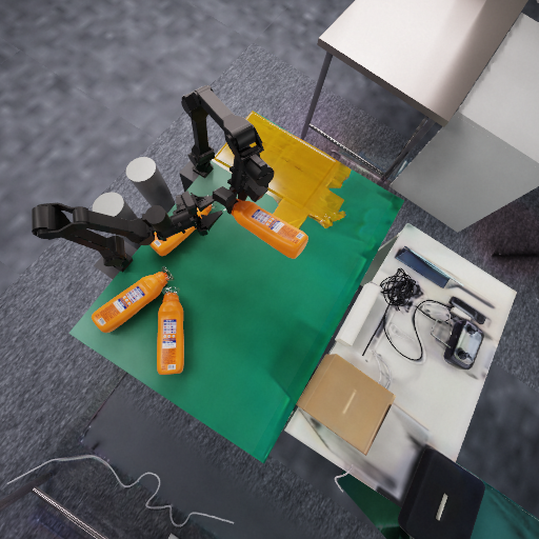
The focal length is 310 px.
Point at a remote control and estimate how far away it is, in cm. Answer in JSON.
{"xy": [464, 357], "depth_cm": 118.4}
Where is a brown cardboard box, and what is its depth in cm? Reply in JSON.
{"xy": [327, 388], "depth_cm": 101.8}
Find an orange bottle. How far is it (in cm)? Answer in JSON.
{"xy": [170, 311], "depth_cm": 107.2}
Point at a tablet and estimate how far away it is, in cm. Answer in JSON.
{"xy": [437, 273], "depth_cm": 128.7}
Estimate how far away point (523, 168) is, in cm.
162.9
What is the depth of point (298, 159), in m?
1.382
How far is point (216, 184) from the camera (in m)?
1.304
